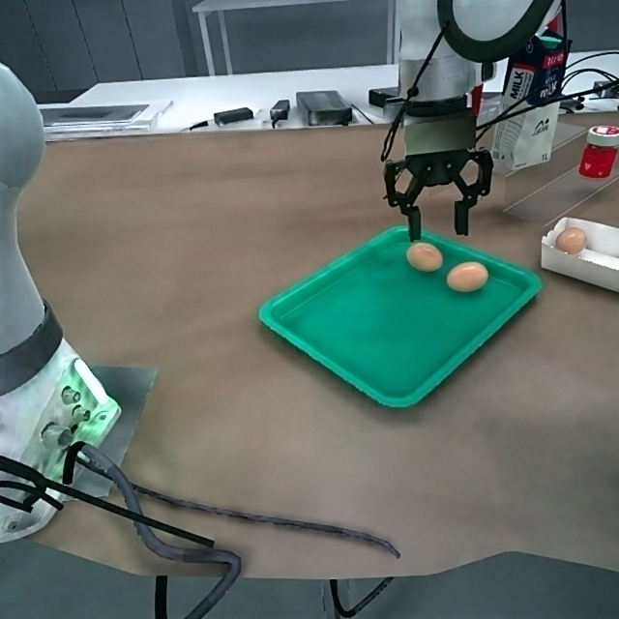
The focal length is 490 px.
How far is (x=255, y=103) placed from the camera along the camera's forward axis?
5.327 feet

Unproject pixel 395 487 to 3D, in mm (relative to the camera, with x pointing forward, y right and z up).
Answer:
(478, 84, -175)

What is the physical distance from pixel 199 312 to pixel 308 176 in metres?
0.494

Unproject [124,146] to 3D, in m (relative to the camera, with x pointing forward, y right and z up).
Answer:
(1.321, -0.503, 0.442)

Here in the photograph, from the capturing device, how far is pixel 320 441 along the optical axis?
1.730 feet

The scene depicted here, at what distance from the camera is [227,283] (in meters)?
0.774

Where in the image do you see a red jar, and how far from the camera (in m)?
(595, 167), 0.881 m

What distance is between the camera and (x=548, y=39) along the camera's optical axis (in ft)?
2.343

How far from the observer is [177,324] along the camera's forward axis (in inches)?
27.66

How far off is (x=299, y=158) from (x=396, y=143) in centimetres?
24.3

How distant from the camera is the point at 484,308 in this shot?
67.6 centimetres

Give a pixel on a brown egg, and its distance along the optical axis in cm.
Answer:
(462, 280), 68.1 cm

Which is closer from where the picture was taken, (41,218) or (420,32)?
(420,32)

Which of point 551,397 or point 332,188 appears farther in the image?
point 332,188

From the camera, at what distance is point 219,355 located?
25.40 inches

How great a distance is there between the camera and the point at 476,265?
2.249 ft

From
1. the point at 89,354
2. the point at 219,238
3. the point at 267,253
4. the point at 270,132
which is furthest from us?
the point at 270,132

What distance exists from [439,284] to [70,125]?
53.57 inches

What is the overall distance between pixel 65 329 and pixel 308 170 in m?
0.631
